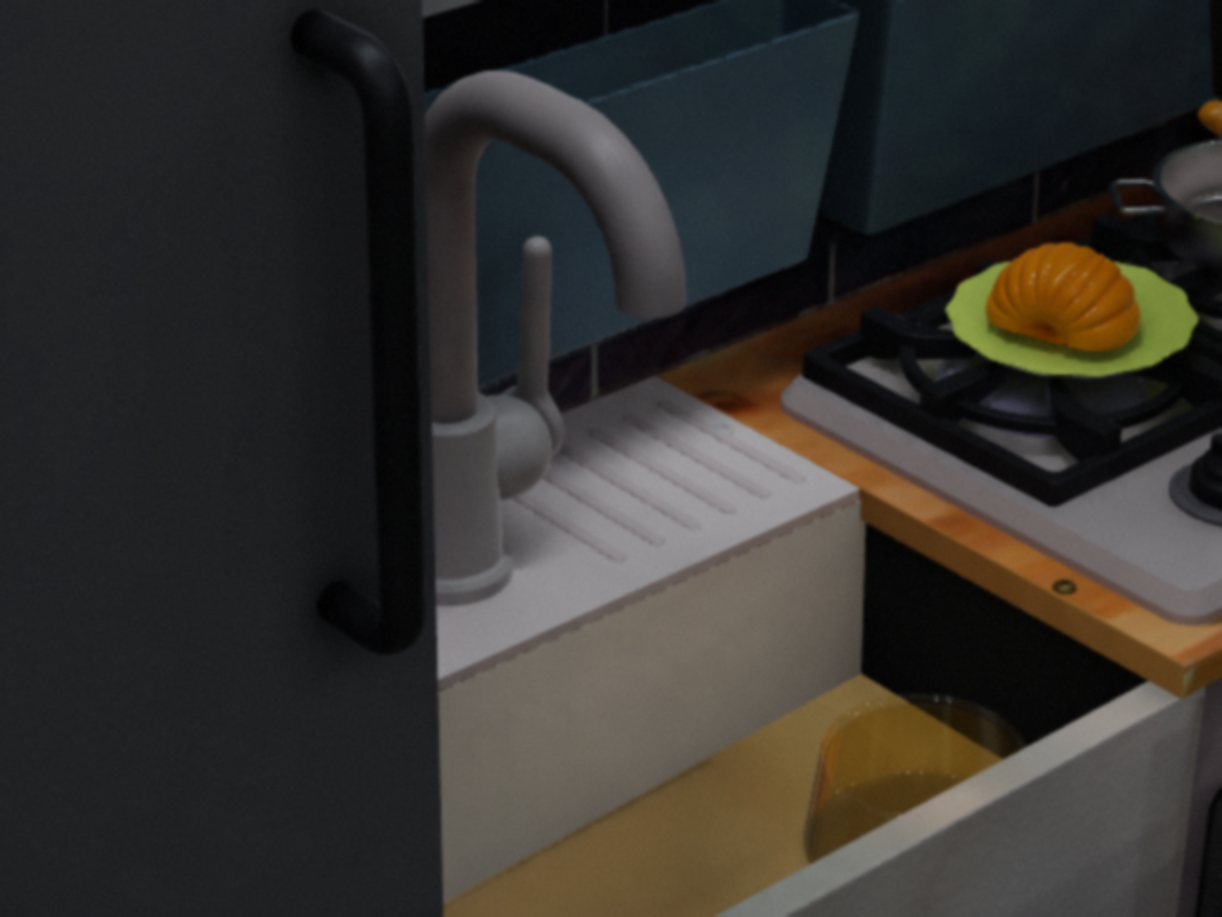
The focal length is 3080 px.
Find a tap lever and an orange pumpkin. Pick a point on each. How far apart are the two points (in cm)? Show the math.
Tap lever: at (539, 327), depth ≈ 118.5 cm
Orange pumpkin: at (1075, 287), depth ≈ 127.8 cm
Difference across the image ≈ 22.1 cm
Depth difference = 127.8 - 118.5 = 9.3 cm
Straight-line distance = sqrt(difference across the image^2 + depth difference^2) = sqrt(22.1^2 + 9.3^2) = 24.0 cm
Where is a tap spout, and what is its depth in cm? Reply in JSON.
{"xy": [461, 123], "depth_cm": 108.1}
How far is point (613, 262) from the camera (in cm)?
103.9
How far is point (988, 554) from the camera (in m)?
1.222
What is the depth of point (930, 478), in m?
1.262
